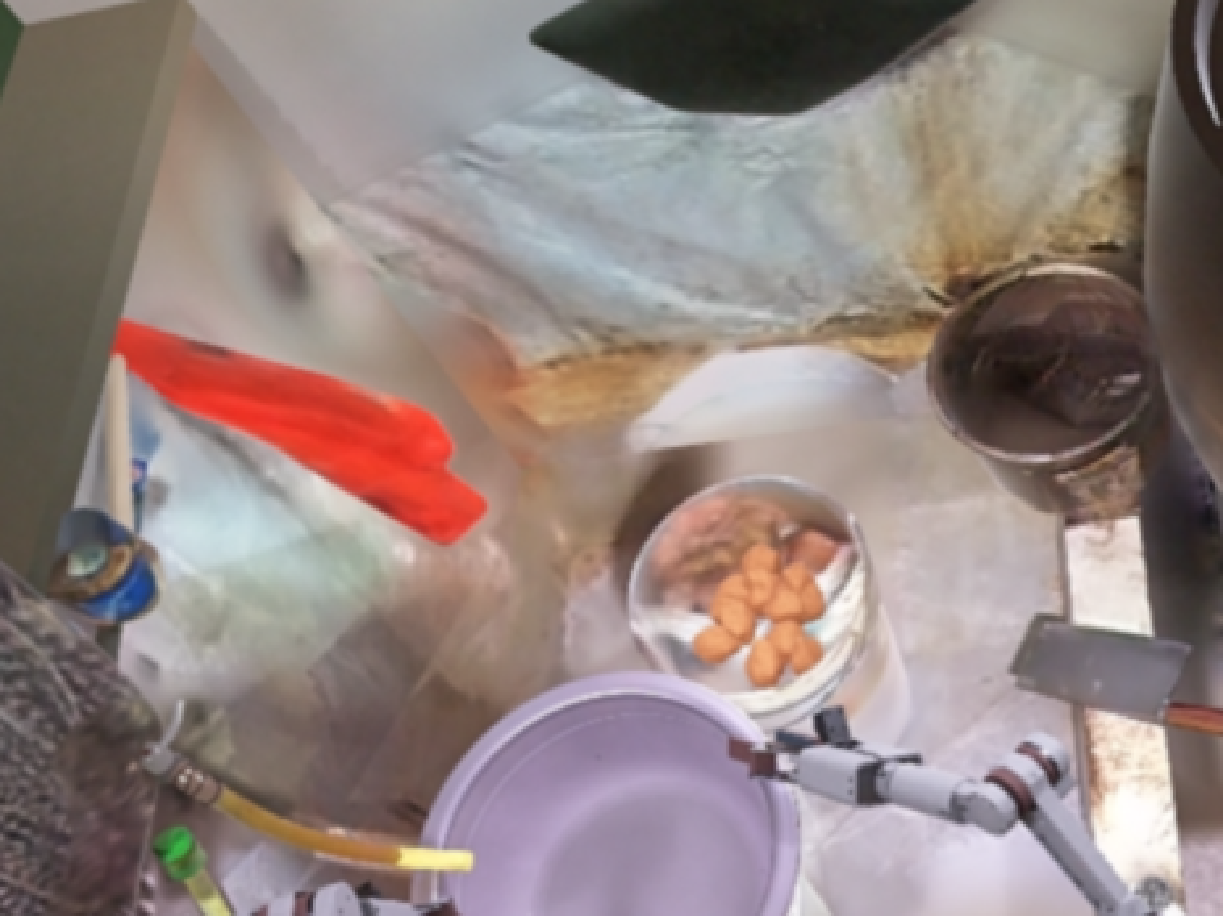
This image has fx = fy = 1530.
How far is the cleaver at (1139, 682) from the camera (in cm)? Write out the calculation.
True size ≈ 10.8 cm
Opposite edges: (1132, 718), (1150, 634)
Size in pixels = √((1150 − 1132)² + (718 − 634)²) = 86 px
Depth = focal length × true size ÷ size in pixels = 1530 × 10.8 ÷ 86 = 192.1 cm
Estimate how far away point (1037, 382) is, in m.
2.05
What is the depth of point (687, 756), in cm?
165.7
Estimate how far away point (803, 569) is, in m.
1.81
